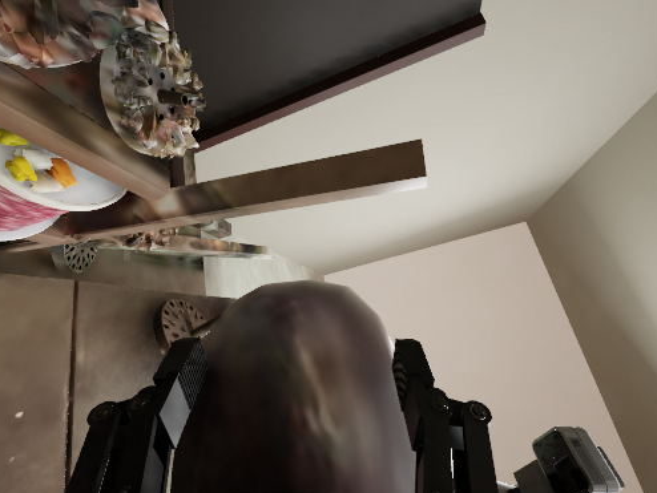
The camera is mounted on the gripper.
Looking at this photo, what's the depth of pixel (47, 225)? The camera is 289 millimetres from pixel (47, 225).
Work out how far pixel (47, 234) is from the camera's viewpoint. Depth: 291 millimetres.
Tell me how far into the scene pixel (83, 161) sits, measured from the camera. About 223 millimetres from the camera.
